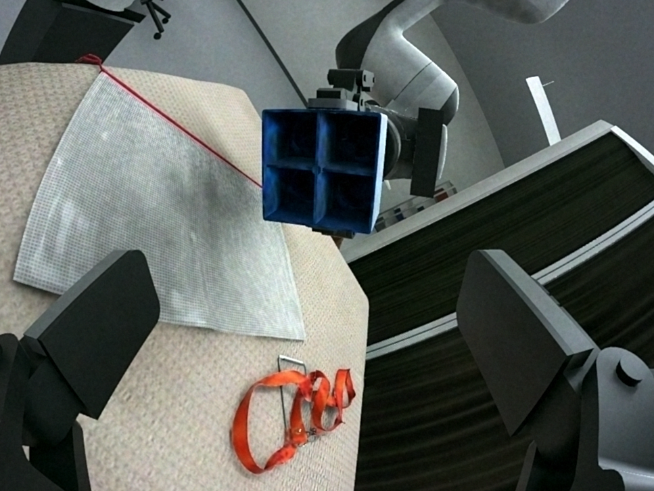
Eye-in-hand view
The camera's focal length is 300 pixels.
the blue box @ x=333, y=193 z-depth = 18.8 cm
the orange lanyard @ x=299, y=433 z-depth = 26.5 cm
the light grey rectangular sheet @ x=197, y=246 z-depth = 27.9 cm
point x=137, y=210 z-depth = 22.4 cm
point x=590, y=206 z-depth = 60.5 cm
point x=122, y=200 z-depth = 21.0 cm
